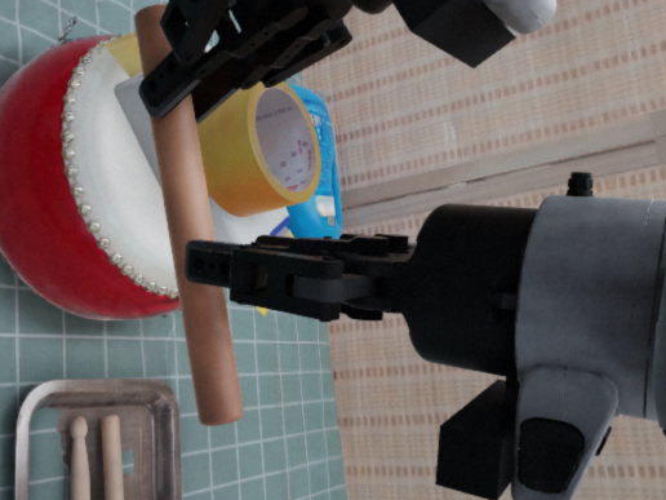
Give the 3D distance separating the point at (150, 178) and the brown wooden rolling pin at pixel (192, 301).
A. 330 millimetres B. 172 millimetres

B.

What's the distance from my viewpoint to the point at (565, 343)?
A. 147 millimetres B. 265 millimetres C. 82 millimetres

B.

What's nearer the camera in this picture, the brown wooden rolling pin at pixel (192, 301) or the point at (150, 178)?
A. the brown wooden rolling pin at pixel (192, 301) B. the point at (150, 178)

A.

